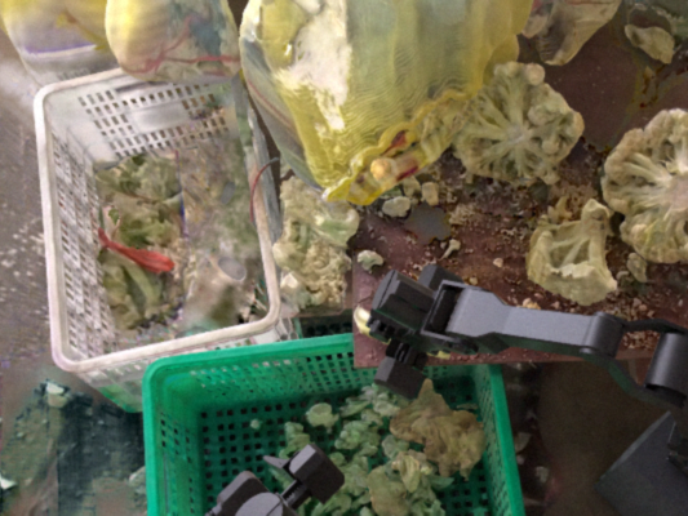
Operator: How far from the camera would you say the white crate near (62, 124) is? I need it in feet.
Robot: 5.9 feet
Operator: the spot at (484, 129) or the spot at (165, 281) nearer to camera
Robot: The spot at (484, 129)
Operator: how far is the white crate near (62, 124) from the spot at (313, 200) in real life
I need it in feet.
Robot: 1.7 feet
